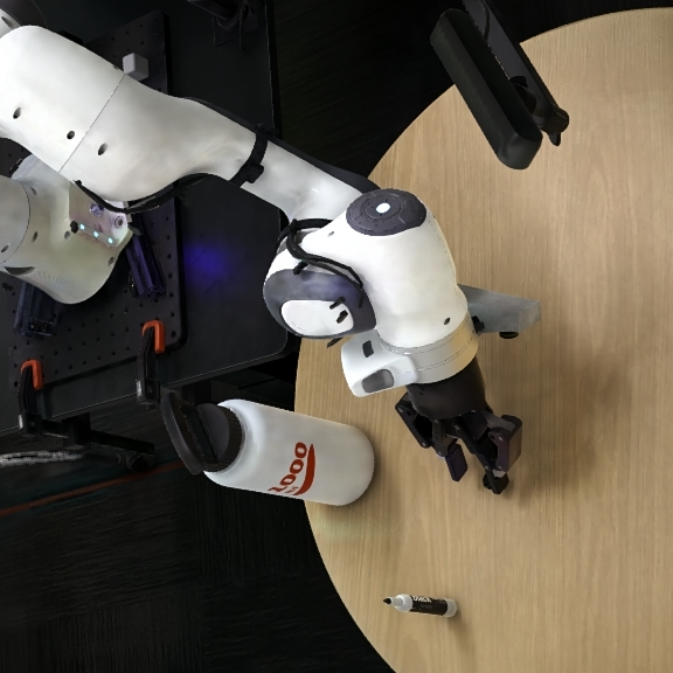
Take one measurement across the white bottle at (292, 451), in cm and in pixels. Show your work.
True span ≈ 8.9 cm
Edges: (283, 496), (300, 413)
Span in the image = √((300 - 283)² + (496 - 413)²) = 85 px
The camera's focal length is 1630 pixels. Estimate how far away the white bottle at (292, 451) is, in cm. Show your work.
Distance = focal length × true span / span in the image = 1630 × 8.9 / 85 = 170.7 cm
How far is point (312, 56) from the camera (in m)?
2.881
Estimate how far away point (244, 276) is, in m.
1.948
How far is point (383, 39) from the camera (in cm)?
278.5
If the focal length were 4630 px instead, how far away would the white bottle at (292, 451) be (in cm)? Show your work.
Distance = focal length × true span / span in the image = 4630 × 8.9 / 85 = 484.8 cm
